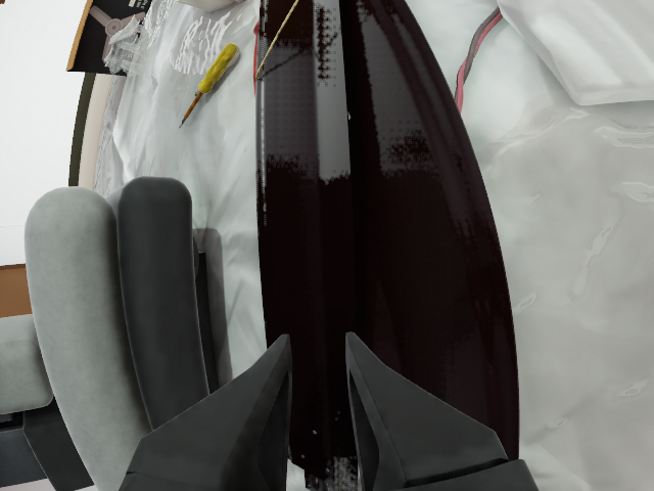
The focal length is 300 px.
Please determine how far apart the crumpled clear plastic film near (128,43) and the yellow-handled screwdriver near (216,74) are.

47.0 centimetres.

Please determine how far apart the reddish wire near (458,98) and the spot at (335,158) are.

7.9 centimetres.

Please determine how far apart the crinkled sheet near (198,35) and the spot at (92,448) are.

50.8 centimetres.

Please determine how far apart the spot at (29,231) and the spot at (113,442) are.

18.5 centimetres.

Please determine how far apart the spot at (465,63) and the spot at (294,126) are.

11.9 centimetres.

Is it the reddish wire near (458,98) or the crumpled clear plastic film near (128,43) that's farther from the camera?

The crumpled clear plastic film.

